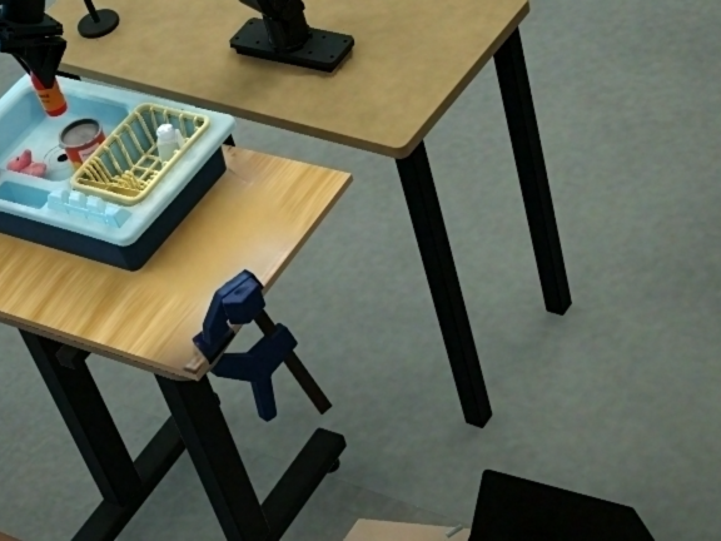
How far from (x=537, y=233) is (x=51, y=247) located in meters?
0.92

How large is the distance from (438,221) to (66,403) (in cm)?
65.9

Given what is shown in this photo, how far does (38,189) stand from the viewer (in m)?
2.44

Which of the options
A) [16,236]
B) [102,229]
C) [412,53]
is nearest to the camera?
[102,229]

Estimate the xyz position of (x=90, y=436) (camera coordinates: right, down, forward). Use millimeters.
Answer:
(-436, 268, 2831)

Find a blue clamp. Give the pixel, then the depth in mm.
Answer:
[230,306], 2213 mm

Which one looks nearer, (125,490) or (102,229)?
(102,229)

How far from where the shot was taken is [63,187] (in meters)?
2.42

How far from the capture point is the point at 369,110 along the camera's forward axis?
2582 mm

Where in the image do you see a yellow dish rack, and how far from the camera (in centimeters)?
(125, 194), 240.2 centimeters

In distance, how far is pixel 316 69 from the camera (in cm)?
268.5

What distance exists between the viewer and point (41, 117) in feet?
8.69

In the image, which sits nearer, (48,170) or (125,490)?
(48,170)

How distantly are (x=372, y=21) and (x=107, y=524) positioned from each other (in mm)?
945

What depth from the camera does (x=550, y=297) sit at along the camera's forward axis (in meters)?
3.12

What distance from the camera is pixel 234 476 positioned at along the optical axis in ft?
8.91

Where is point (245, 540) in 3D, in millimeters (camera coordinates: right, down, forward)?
(-182, 429, 2786)

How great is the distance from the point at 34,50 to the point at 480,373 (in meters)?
0.96

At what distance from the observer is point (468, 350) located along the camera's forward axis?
2.87 metres
